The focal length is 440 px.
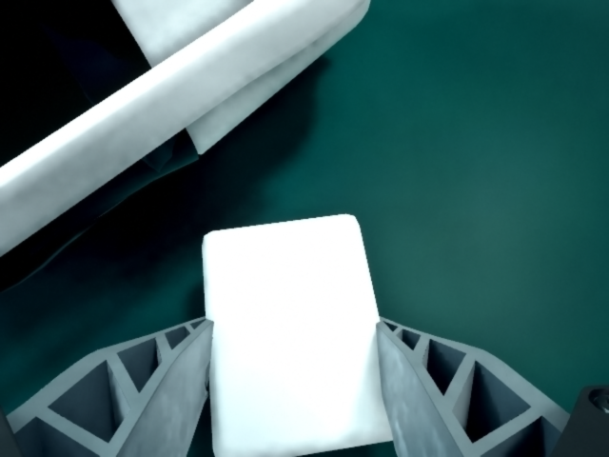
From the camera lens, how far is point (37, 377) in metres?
0.13

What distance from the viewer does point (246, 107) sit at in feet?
0.38

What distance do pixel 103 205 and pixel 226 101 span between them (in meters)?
0.04

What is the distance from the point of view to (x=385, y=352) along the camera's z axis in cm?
9.6

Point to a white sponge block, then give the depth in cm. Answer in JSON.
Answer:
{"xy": [314, 360], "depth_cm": 10.3}

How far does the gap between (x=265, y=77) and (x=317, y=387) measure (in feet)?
0.25

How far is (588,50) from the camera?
0.18 m

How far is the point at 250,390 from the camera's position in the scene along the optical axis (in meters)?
0.10

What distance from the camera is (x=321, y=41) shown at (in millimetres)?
118

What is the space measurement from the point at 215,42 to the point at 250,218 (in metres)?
0.07

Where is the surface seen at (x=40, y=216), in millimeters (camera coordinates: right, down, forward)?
(-49, -2, 82)

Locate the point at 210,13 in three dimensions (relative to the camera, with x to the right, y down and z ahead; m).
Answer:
(-0.018, -0.041, 0.085)

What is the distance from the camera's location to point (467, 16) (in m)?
0.19

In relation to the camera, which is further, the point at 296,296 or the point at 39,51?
the point at 296,296

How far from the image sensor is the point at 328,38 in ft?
0.40

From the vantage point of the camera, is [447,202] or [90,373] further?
[447,202]

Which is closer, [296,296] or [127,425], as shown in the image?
[127,425]

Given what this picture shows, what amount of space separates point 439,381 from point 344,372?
21mm
